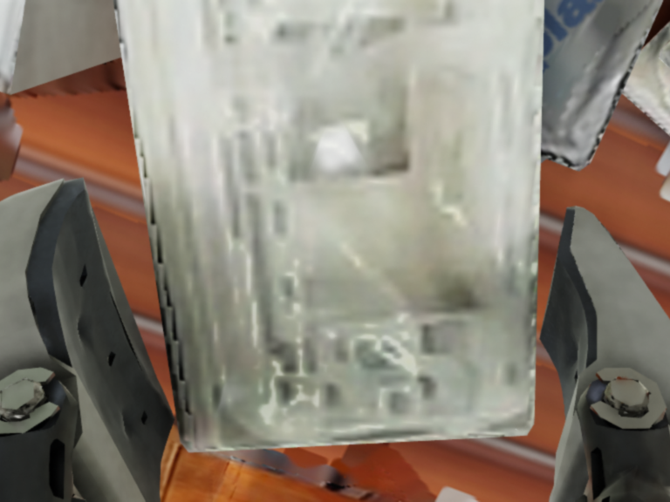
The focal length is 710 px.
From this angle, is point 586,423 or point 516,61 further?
point 516,61

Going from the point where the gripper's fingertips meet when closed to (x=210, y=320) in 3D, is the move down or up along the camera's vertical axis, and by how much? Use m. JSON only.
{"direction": "down", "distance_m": 0.018}

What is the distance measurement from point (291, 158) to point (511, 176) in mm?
37

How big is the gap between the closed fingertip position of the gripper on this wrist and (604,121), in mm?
59

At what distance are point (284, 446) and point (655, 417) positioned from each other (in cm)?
7.5

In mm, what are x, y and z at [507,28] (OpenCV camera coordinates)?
(27, -35, 109)

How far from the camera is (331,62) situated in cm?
11.2

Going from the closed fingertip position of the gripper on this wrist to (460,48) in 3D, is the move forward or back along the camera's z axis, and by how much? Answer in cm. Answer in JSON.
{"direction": "back", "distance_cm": 2.3}

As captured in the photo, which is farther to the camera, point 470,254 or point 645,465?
point 470,254

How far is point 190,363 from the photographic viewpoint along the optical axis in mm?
130

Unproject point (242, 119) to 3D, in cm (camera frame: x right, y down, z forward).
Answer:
(-1.5, -2.1, 11.6)

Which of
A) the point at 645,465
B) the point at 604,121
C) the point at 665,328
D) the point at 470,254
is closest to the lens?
the point at 645,465

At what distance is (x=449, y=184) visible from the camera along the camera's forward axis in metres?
0.12

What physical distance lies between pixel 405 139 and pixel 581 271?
35mm

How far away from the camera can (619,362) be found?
0.309 feet

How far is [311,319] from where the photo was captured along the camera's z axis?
0.13 metres

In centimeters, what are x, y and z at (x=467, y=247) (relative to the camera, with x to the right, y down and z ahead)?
(2.3, -0.1, 12.0)

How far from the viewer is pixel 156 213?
0.400ft

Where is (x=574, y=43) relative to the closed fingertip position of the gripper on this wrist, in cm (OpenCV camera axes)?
(4.6, -3.5, 0.5)

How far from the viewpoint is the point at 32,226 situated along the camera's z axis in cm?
9.2

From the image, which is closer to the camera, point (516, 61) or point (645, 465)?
point (645, 465)

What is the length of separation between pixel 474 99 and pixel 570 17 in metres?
0.04

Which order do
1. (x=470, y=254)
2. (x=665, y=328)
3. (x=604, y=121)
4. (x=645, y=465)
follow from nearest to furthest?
(x=645, y=465) → (x=665, y=328) → (x=470, y=254) → (x=604, y=121)

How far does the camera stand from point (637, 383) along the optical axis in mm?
82

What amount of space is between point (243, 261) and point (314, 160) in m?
0.02

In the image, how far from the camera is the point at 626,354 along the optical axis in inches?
3.74

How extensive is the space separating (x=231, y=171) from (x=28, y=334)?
1.77 inches
